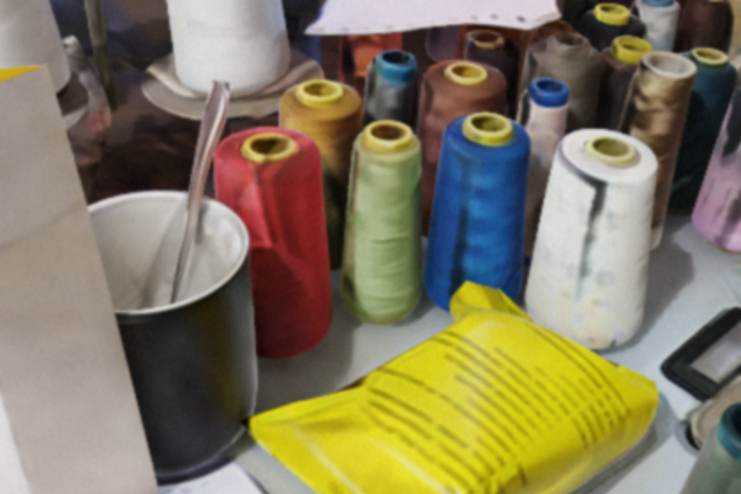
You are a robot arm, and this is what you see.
Can you estimate how wide the light green thread cone at (380, 284) actually is?
A. 5.6 inches
B. 3.6 inches
C. 1.5 inches
D. 2.3 inches
C. 1.5 inches
Between the light green thread cone at (380, 284) and the yellow packet at (426, 470), which is further from where the shot was taken?
A. the yellow packet
B. the light green thread cone
B. the light green thread cone
Can you estimate how long the light green thread cone at (380, 284) is?
A. 2.3 inches
B. 4.2 inches
C. 7.8 inches
B. 4.2 inches
